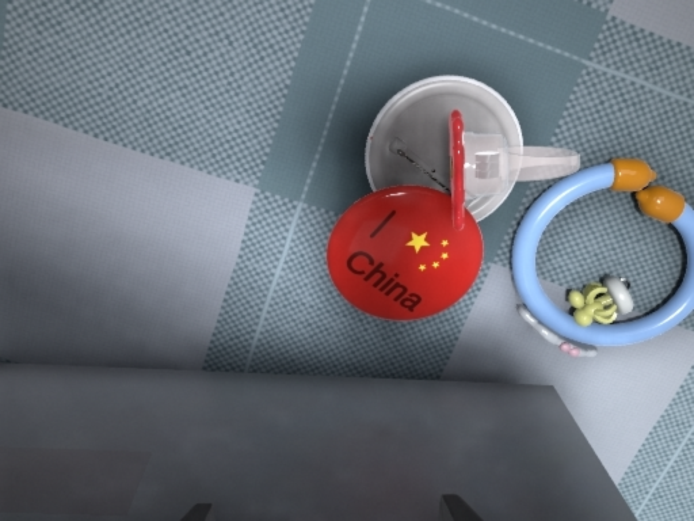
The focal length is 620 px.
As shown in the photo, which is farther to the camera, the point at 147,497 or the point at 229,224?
the point at 229,224

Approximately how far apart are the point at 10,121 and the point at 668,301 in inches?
7.76

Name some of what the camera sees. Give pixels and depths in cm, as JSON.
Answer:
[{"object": "small yellow green charm", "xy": [618, 292], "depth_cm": 17.8}, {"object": "red round badge", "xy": [405, 243], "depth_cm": 17.1}, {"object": "red clear trinket", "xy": [496, 166], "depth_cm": 15.1}, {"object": "light blue bangle", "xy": [654, 206], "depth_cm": 17.2}]

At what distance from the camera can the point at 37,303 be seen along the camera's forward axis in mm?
186

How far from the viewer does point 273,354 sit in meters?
0.20

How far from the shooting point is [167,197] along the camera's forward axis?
17.6 cm

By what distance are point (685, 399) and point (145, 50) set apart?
0.653 ft

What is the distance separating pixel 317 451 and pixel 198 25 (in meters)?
0.12

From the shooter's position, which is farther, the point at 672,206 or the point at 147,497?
the point at 672,206

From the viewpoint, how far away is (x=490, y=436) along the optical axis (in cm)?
17.3

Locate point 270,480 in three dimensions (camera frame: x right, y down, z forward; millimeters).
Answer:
(-19, 54, 151)

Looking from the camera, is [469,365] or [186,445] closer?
[186,445]

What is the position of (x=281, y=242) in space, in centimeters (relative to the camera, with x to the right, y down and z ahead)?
(-1.9, -0.5, 18.1)

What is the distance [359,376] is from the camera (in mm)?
199

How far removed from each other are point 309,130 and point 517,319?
0.284 ft

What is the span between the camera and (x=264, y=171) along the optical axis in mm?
174

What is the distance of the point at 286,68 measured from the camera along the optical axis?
0.538 feet

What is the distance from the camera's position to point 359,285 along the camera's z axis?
0.18m
